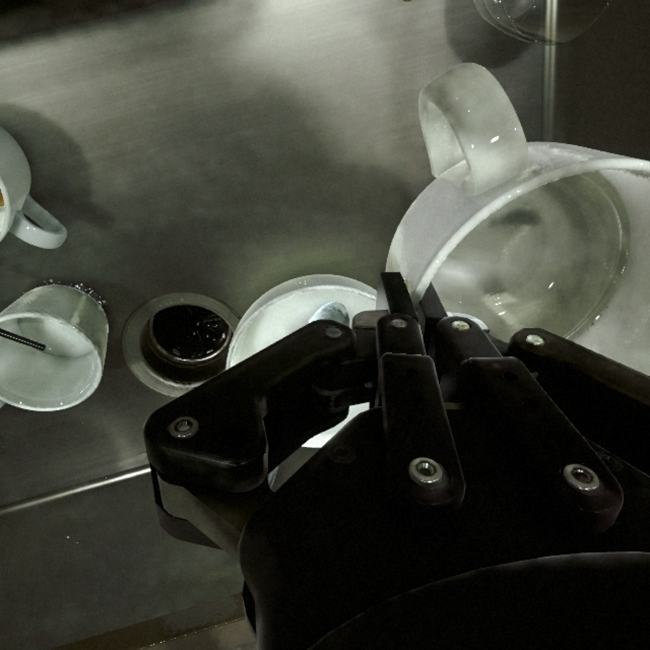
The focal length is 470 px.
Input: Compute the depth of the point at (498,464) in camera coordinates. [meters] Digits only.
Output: 0.086
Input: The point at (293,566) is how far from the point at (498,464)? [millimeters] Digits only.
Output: 42
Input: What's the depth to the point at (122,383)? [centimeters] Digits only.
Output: 45.4
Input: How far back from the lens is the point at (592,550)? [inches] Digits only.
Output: 2.8
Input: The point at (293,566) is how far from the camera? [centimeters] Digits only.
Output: 6.7
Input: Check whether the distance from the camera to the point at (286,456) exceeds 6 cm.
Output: yes
